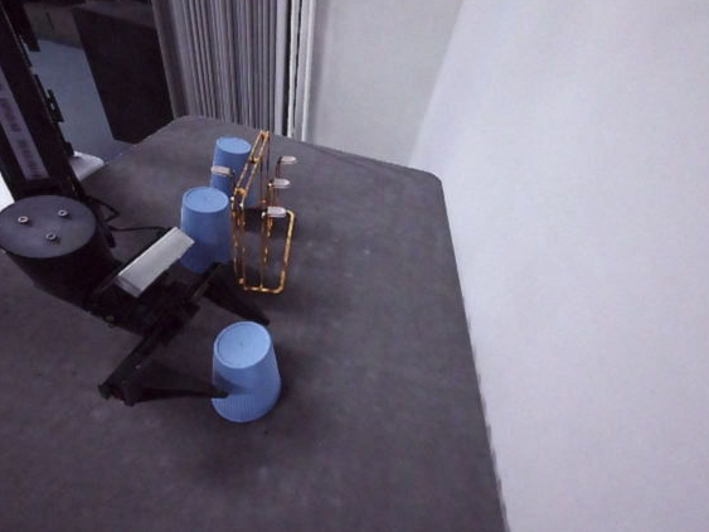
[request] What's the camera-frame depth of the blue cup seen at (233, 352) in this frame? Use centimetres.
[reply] Looks like 32.8 cm.
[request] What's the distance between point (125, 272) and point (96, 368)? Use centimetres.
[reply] They're about 22.3 cm apart.
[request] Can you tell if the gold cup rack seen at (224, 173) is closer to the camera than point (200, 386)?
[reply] no
